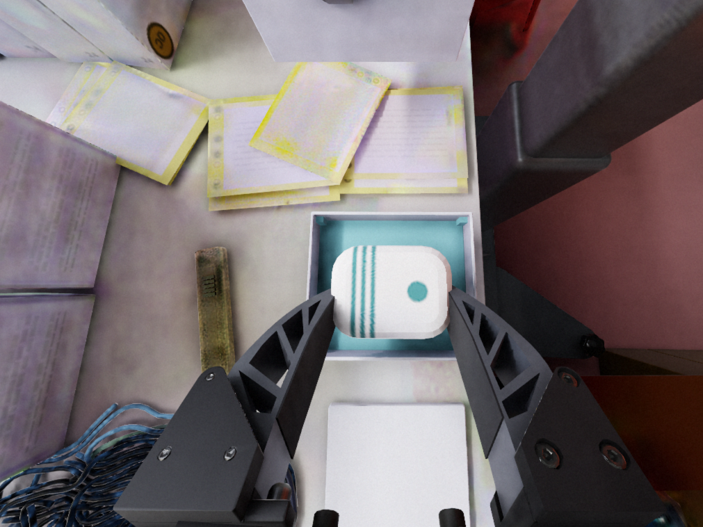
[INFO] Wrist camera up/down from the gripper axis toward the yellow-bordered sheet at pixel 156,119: Up
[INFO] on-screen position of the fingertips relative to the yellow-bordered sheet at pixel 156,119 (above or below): Below
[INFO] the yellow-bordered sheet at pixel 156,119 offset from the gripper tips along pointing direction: 124 millimetres
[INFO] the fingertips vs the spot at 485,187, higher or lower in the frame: Lower
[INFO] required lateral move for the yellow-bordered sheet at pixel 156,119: Left
